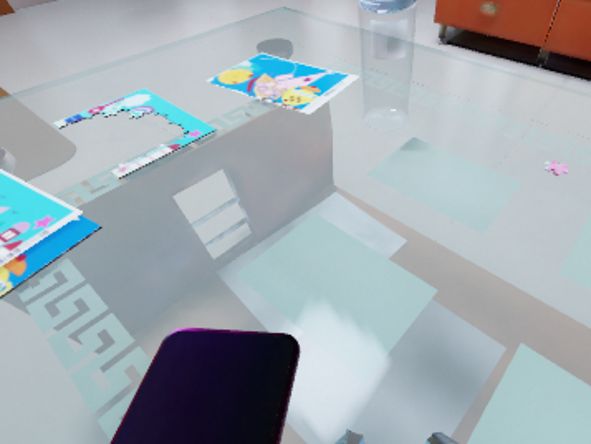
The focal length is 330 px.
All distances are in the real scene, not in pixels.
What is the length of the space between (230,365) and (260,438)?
0.043m

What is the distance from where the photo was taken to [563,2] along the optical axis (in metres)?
1.035

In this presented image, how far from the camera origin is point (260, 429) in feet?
0.560

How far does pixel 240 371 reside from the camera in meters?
0.194

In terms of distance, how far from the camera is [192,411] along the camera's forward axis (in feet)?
0.612

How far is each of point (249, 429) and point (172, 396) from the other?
0.046 meters

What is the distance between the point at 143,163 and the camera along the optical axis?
373mm

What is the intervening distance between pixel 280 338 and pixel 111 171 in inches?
9.99

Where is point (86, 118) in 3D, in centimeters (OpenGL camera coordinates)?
(-21.0, 11.2, -46.0)

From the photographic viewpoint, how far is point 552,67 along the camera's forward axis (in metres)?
1.203

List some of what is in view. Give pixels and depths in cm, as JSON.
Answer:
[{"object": "blue picture card", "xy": [305, 88], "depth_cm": 43.7}, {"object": "clear jar", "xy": [396, 42], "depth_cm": 28.2}]

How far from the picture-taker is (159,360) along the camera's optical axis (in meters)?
0.212

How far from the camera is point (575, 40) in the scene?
105.6 centimetres

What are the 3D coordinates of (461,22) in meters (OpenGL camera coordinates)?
(0.770, 0.880, -1.369)
